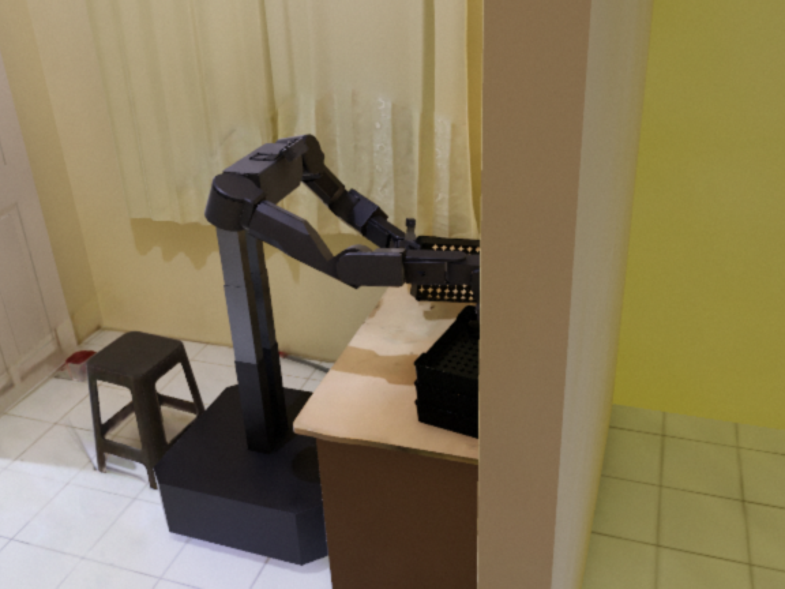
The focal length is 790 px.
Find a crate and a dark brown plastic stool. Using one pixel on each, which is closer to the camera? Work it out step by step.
Crate: pixel (427, 367), depth ≈ 185.9 cm
Dark brown plastic stool: pixel (142, 355), depth ≈ 282.4 cm
Depths: 185.9 < 282.4
Closer: crate
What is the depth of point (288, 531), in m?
2.40
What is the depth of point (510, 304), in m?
1.05
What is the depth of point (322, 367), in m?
3.49
